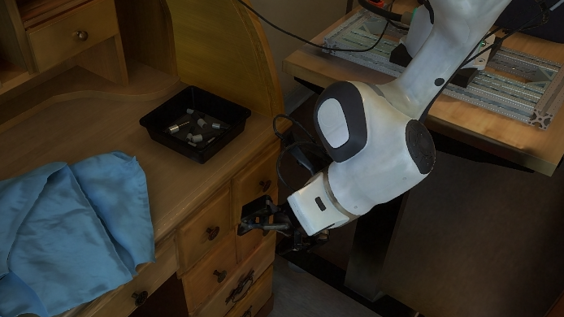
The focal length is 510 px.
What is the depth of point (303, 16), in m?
2.18
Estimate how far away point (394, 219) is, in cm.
128.9
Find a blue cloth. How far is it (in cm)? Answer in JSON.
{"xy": [45, 213], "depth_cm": 87.5}
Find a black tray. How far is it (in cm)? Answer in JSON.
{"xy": [201, 100], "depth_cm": 113.4}
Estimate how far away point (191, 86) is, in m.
1.14
